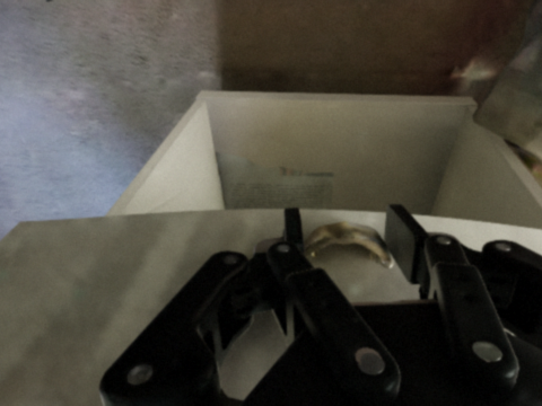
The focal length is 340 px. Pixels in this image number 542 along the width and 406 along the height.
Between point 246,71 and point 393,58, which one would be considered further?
point 246,71

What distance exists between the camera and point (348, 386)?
66 mm

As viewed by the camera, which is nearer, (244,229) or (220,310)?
(220,310)

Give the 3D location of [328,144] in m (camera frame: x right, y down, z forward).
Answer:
(0.099, -0.100, 0.582)

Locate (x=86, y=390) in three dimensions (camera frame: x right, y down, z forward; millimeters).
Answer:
(-68, 69, 131)

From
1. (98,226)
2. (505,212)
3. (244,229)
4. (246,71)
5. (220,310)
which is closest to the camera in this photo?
(220,310)

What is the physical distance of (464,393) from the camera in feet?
0.218

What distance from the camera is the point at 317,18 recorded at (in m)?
0.577

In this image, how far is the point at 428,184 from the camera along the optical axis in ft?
1.986

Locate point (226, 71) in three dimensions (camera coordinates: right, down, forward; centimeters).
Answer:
(-8.3, -25.1, 65.7)

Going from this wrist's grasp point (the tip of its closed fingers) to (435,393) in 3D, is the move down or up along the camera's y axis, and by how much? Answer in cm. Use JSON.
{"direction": "down", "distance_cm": 2.9}

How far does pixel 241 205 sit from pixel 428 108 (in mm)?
387

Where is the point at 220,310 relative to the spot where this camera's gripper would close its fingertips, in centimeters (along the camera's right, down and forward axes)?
(-5.3, 2.8, -4.8)

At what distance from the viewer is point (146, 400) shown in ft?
0.231

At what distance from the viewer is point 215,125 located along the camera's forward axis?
1.930ft

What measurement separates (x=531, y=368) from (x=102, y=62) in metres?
0.784

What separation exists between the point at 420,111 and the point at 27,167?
35.44 inches

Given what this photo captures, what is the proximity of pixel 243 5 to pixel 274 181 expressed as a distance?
30.6 centimetres

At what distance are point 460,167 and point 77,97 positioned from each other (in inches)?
29.54

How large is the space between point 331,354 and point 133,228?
162 millimetres

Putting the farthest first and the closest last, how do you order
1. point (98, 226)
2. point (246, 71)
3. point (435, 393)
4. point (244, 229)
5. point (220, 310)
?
point (246, 71) > point (98, 226) > point (244, 229) > point (220, 310) > point (435, 393)

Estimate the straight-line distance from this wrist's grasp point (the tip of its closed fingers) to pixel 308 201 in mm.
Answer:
500

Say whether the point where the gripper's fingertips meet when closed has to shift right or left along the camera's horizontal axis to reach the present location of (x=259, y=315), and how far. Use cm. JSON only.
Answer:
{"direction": "left", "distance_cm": 4.1}

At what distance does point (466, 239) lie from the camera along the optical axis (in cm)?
17.3

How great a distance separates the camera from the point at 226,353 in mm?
110

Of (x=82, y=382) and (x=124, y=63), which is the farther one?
(x=124, y=63)

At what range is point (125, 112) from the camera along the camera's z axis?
29.26 inches
